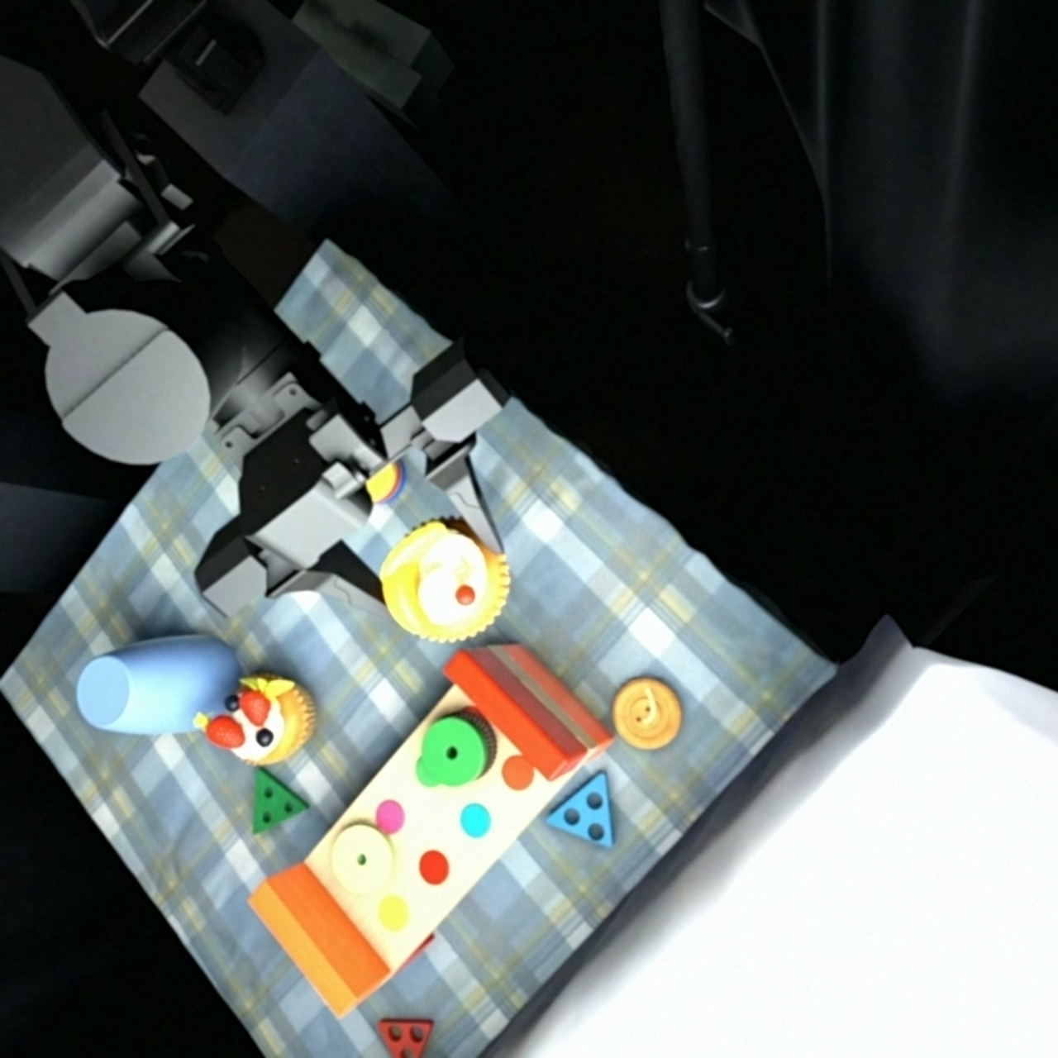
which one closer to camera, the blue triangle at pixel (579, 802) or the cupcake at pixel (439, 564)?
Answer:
cupcake
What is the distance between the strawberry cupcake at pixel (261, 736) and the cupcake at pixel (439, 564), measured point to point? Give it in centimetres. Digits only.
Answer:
25
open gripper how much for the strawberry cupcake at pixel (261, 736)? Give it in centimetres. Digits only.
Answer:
7
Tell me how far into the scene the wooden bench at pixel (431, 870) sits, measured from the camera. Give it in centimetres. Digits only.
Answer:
56
